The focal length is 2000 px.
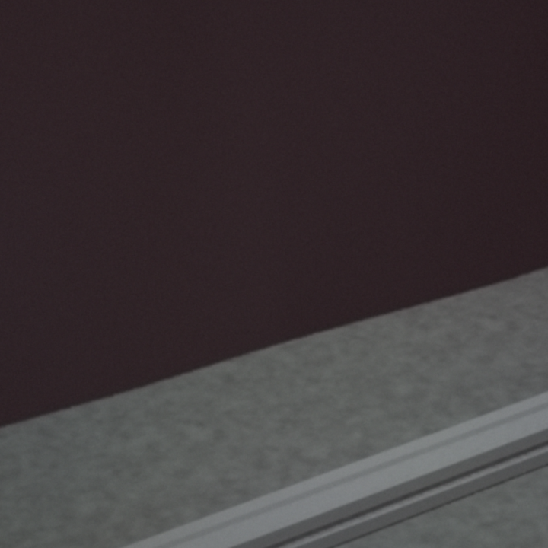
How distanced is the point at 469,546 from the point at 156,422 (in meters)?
0.295

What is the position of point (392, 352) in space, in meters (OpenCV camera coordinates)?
(0.101, 0.067, 1.698)

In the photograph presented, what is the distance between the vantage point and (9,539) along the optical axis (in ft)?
4.922

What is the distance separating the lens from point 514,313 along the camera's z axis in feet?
5.722

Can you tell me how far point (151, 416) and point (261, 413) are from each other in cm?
8.9

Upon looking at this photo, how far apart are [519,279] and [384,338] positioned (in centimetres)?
15.4

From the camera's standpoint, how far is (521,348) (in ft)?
5.569

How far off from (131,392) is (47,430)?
0.082 metres

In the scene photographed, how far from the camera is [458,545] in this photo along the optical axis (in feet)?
4.839

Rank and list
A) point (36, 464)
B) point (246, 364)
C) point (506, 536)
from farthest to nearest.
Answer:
point (246, 364)
point (36, 464)
point (506, 536)

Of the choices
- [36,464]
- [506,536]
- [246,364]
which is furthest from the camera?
[246,364]

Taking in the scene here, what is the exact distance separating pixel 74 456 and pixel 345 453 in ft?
0.707

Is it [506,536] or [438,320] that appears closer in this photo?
[506,536]

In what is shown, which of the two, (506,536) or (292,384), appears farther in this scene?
(292,384)

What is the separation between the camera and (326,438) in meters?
1.595

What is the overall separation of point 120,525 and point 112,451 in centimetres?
9.5

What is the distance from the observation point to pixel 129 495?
1541 millimetres

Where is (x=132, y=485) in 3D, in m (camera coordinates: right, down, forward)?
(-0.110, 0.164, 1.552)

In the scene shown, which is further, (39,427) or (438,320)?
(438,320)

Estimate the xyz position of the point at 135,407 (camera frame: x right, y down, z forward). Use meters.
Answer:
(-0.114, 0.110, 1.642)

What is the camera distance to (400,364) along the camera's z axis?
168.3 cm

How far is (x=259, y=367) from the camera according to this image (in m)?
1.686

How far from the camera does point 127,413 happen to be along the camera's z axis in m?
1.635
